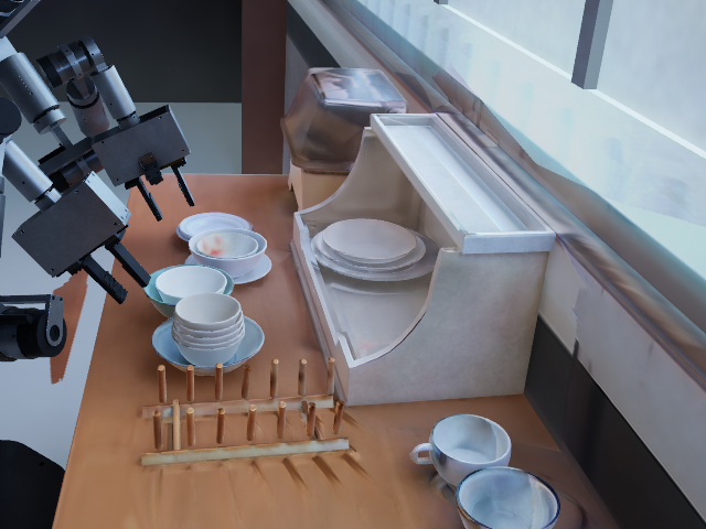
[request] I need to know: is the white teacup near (449, 450) nearer the camera than the large white plate near (366, 236) is? Write 1 for yes and 0 for no.
[reply] 1
[request] How much extra distance from the camera does the surface at (363, 71) have compared with the wooden plate rack near (246, 452) in meters? Number only.
[reply] 0.81
[request] How much distance separates the camera from the small white bowl near (243, 248) in meters? Number only.
[reply] 1.58
[request] 3 meters — is the surface at (66, 62) closer than that to the camera? Write 1 for yes and 0 for no.
[reply] 1
[request] Can you tell how far the surface at (302, 268) is from the camera in meters? Number only.
[reply] 1.59
[request] What's the camera's distance to the surface at (67, 217) in meters? Number only.
[reply] 1.17
[request] What depth would a depth sensor at the camera report for the surface at (180, 346) in meters? Number only.
[reply] 1.23
[request] What's the range from the camera to the surface at (14, 153) in meters? Number only.
[reply] 1.14
